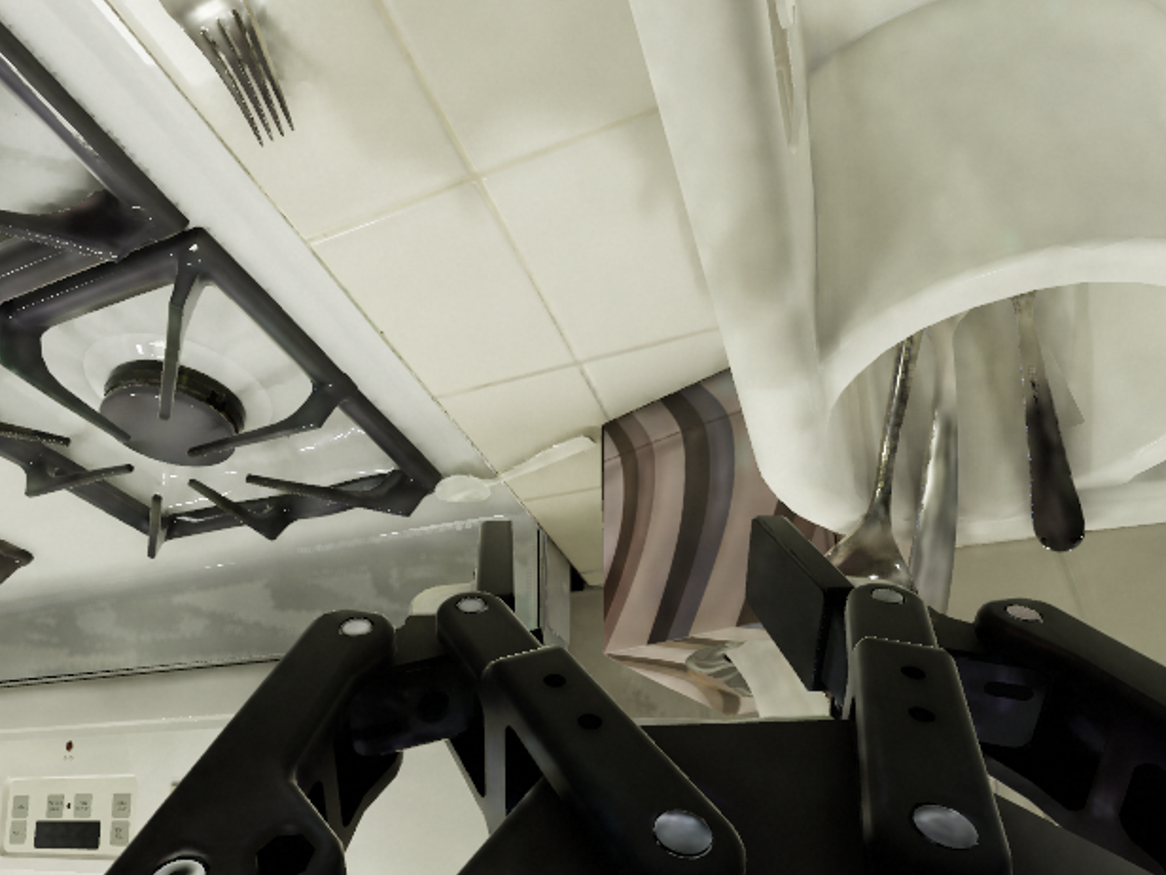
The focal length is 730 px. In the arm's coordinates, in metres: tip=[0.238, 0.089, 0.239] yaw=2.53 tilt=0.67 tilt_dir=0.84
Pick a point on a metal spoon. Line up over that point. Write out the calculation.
Metal spoon: at (1043, 461)
Spot straight below the gripper: (619, 136)
Gap right in the picture ≈ 0.136 m
Gap up in the picture ≈ -0.039 m
Picture right, in the arm's axes = (cos(yaw), sin(yaw)) = (cos(2.53), sin(2.53)) = (-0.819, 0.574)
Picture up, in the arm's axes = (-sin(yaw), cos(yaw)) = (-0.574, -0.819)
Move = gap right × picture right + gap up × picture up = 0.136 × (-0.819, 0.574) + (-0.039) × (-0.574, -0.819) = (-0.089, 0.110) m
New position = tip + move = (0.238, 0.089) + (-0.089, 0.110) = (0.149, 0.199) m
Length of the move = √((-0.089)² + 0.110²) = 0.141 m
Lined up before moving (within 0.02 m)? 0.141 ≥ 0.02, so no
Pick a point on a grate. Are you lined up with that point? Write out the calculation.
Grate: at (19, 317)
Spot straight below the gripper: (619, 136)
Gap right in the picture ≈ -0.282 m
Gap up in the picture ≈ -0.108 m
Picture right, in the arm's axes = (cos(yaw), sin(yaw)) = (cos(2.53), sin(2.53)) = (-0.819, 0.574)
Picture up, in the arm's axes = (-sin(yaw), cos(yaw)) = (-0.574, -0.819)
Move = gap right × picture right + gap up × picture up = -0.282 × (-0.819, 0.574) + (-0.108) × (-0.574, -0.819) = (0.293, -0.073) m
New position = tip + move = (0.238, 0.089) + (0.293, -0.073) = (0.531, 0.016) m
Length of the move = √(0.293² + (-0.073)²) = 0.302 m
Lined up (within 0.02 m)? 0.302 ≥ 0.02, so no
